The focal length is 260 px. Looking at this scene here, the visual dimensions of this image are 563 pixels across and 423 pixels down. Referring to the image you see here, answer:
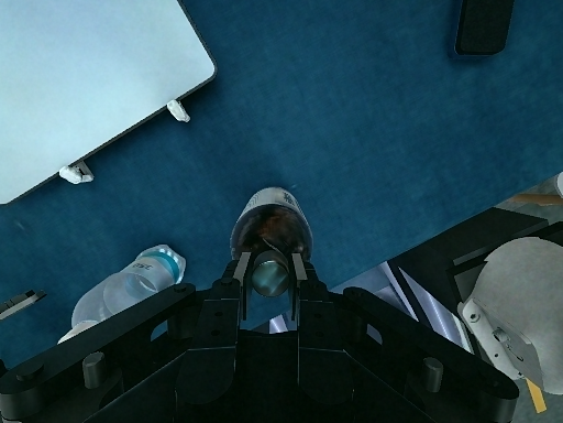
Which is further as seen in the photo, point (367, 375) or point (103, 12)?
point (103, 12)

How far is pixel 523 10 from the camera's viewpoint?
0.301 metres

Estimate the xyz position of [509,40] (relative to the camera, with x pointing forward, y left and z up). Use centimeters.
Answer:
(30.7, -27.3, 20.5)

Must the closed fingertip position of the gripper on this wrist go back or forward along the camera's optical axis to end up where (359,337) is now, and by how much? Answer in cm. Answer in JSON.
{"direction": "back", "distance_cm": 4.6}

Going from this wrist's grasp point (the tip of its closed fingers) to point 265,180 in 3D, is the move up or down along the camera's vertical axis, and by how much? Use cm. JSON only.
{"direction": "up", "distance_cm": 7.7}

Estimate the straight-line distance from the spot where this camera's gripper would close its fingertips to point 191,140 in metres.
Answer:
0.233

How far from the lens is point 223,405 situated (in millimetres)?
53

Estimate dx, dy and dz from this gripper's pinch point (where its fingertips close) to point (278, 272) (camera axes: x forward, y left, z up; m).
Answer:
(-0.008, -0.005, 0.002)

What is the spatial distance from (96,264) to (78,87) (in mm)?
227

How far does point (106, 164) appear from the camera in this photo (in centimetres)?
32.2

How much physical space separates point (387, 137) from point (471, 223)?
0.792 ft

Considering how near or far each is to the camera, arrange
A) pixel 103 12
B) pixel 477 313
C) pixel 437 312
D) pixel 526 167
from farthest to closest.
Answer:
1. pixel 437 312
2. pixel 477 313
3. pixel 526 167
4. pixel 103 12

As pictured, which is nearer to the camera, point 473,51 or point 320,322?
point 320,322

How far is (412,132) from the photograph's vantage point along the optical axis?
326mm

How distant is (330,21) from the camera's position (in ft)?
0.973

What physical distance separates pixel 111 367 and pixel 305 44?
33.9 cm

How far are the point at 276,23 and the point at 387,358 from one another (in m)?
0.340

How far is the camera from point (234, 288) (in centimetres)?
10.9

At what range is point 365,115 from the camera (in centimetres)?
31.9

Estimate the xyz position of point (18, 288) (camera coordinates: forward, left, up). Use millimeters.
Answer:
(352, 362, -105)

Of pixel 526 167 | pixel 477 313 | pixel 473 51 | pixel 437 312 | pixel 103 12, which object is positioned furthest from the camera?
pixel 437 312

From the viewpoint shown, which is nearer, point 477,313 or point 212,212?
point 212,212

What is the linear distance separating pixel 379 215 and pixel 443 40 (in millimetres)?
221

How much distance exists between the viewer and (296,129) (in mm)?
320

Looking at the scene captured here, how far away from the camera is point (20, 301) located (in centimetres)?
23.9

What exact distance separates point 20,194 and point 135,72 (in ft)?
0.657

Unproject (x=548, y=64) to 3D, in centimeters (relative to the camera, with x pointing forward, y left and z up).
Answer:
(31.4, -32.7, 18.0)
